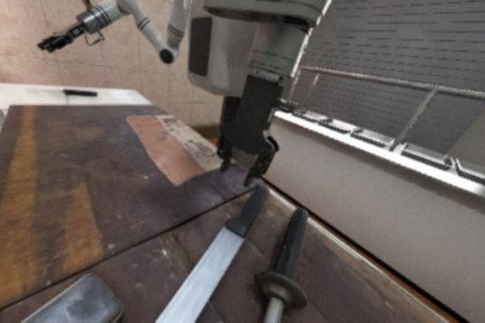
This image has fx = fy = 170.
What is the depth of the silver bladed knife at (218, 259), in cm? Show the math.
True size ≈ 3.2 cm
Opposite edges: (206, 250), (228, 266)
Apparent size = sqrt((228 - 206)^2 + (266 - 250)^2) = 27 px
Depth = focal length * true size / apparent size = 170 * 3.2 / 27 = 20.1 cm
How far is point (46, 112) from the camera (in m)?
0.476
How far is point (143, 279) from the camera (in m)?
0.176
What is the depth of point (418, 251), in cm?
112.6
